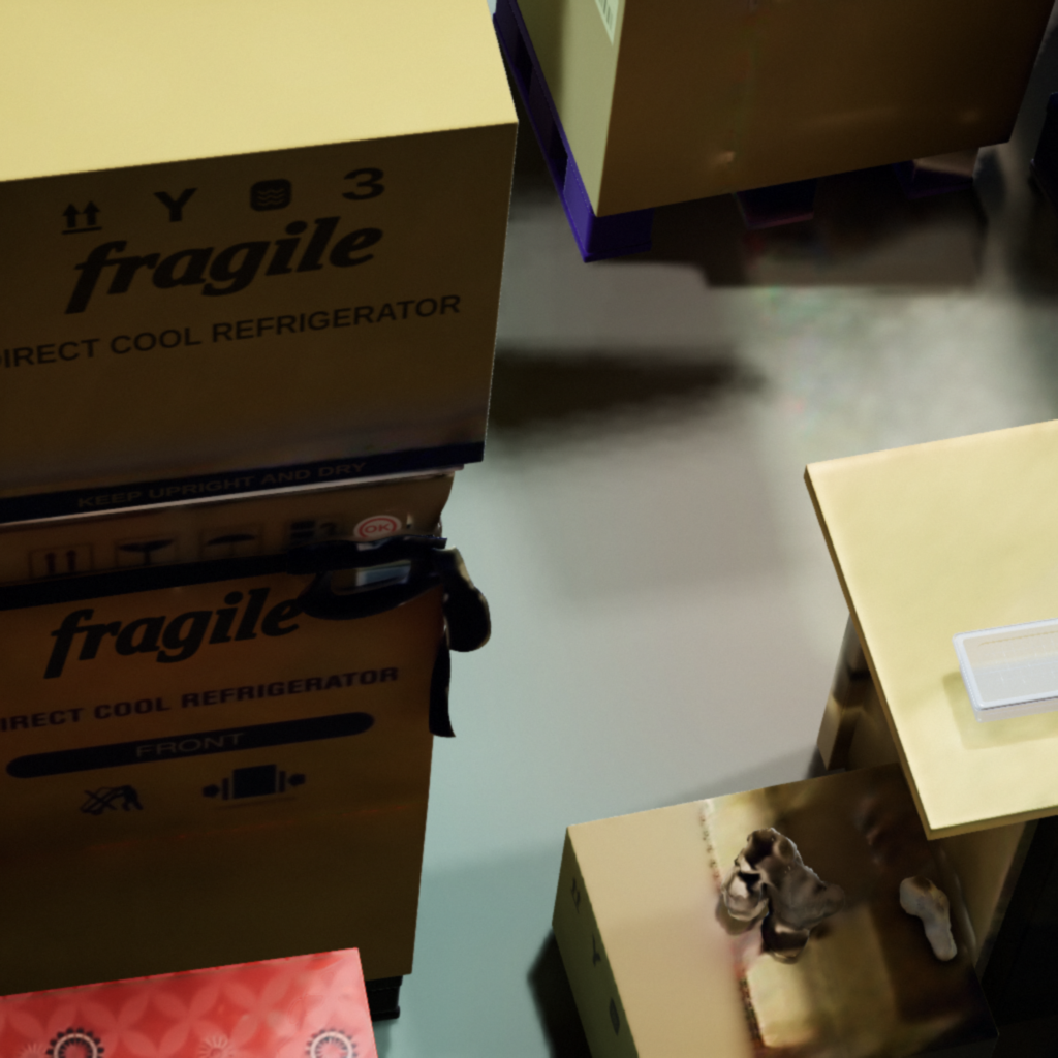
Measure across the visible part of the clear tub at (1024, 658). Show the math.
True size ≈ 12.1 cm
Edge pixels: (1004, 626), (1018, 716)
Apparent size = sqrt((1018 - 1004)^2 + (716 - 626)^2) = 91 px
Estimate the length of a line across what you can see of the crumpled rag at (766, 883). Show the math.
True size ≈ 14.7 cm
Edge pixels: (737, 856), (813, 926)
Apparent size = sqrt((813 - 737)^2 + (926 - 856)^2) = 103 px
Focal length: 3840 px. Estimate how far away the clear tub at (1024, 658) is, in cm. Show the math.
Depth = focal length * true size / apparent size = 3840 * 12.1 / 91 = 510.6 cm
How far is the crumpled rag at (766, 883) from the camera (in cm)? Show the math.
Depth = focal length * true size / apparent size = 3840 * 14.7 / 103 = 548.0 cm
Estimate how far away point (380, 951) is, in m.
5.40
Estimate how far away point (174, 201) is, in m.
3.88
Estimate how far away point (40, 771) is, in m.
4.80
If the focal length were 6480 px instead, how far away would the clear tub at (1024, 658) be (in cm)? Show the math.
Depth = focal length * true size / apparent size = 6480 * 12.1 / 91 = 861.6 cm
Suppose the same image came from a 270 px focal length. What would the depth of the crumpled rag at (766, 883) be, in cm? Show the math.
Depth = focal length * true size / apparent size = 270 * 14.7 / 103 = 38.5 cm
